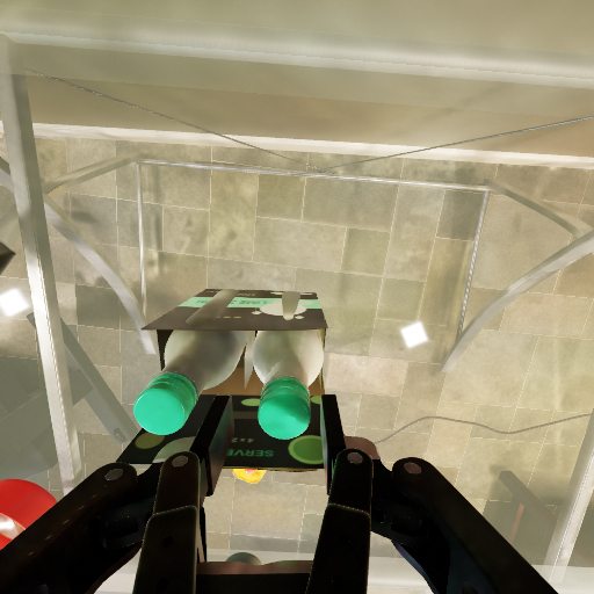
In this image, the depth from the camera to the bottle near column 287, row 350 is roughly 17.9 centimetres.
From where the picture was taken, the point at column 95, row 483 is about 9.0 centimetres away.
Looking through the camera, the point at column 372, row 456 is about 11.6 centimetres away.
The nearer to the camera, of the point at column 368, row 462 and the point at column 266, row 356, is the point at column 368, row 462.
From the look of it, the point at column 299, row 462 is 15.3 centimetres from the camera.
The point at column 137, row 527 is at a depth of 9.4 centimetres.
